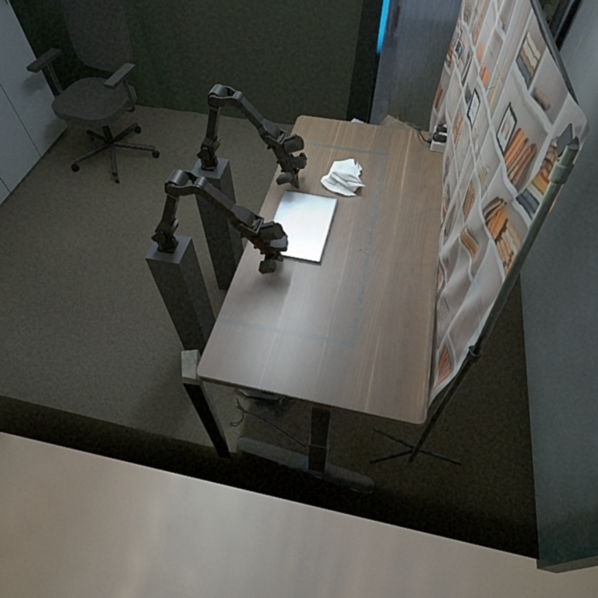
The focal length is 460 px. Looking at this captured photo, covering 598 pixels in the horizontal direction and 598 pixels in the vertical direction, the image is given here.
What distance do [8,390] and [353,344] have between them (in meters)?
1.932

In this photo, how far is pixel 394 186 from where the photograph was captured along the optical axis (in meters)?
2.018

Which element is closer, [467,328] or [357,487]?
[467,328]

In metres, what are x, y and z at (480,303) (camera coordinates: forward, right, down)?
(1.178, 0.461, 0.011)

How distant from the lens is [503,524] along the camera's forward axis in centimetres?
202.8

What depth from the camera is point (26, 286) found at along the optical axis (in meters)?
2.812

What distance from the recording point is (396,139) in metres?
2.208

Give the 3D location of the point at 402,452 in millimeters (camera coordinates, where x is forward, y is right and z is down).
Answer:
(1946, 434, 647)

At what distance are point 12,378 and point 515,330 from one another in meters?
2.758

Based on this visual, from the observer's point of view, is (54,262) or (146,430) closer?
(146,430)

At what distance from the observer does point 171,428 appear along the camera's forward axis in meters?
2.290

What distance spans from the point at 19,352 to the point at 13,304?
0.352 m

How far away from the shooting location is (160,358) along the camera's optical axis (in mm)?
2517

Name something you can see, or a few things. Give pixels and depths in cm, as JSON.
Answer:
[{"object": "white cloth", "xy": [339, 179], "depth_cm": 197.5}]

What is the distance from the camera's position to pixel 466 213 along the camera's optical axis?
1458 mm

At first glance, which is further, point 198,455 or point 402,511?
point 198,455

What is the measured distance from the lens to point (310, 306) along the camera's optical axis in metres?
1.655

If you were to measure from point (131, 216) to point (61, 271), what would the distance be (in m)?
0.584
